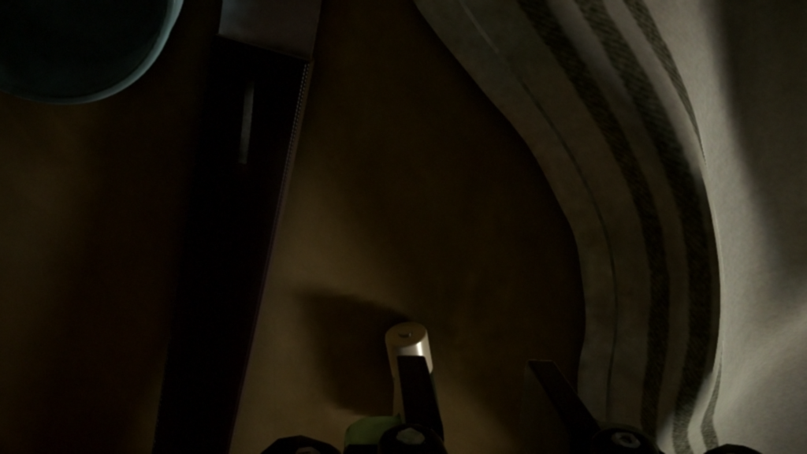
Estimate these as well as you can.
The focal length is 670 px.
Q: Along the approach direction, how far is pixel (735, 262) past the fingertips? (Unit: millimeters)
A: 16 millimeters forward.
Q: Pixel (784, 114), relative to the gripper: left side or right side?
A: I'm going with right.
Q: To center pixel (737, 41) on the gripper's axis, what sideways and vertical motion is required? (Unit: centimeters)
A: Aligning the claw with pixel (737, 41) in the gripper frame takes 6.8 centimeters to the right and 8.6 centimeters up.
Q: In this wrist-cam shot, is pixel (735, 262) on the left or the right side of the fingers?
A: The answer is right.
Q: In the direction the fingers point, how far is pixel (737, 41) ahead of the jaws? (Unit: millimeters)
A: I'd say 15 millimeters.
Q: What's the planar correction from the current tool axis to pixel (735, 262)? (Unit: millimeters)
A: It's 74 millimeters to the right and 28 millimeters up in the gripper's frame.
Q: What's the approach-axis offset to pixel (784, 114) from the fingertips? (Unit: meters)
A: It's 0.013 meters.
